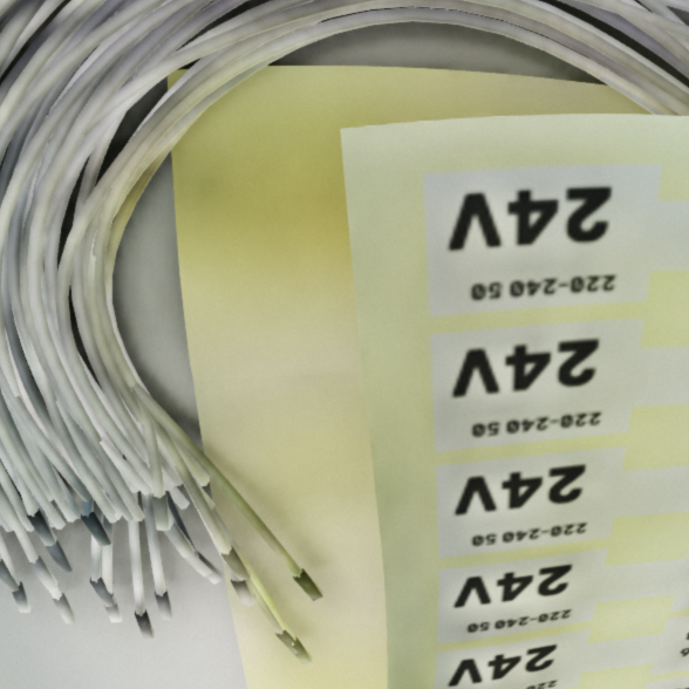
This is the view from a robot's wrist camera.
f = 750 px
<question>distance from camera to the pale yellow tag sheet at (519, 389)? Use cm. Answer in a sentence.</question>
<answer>In this image, the depth of the pale yellow tag sheet at (519, 389) is roughly 7.9 cm.</answer>
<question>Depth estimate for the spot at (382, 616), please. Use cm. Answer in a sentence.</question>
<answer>Along the camera's viewing axis, the spot at (382, 616) is 18.0 cm out.</answer>
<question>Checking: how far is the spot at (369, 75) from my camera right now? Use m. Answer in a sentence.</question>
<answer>In this image, the depth of the spot at (369, 75) is roughly 0.119 m.</answer>
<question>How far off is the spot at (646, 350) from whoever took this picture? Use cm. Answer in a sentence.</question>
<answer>Looking through the camera, the spot at (646, 350) is about 7.6 cm away.</answer>
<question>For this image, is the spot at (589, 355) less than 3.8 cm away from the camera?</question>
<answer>No.</answer>
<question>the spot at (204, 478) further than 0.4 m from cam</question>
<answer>No.</answer>
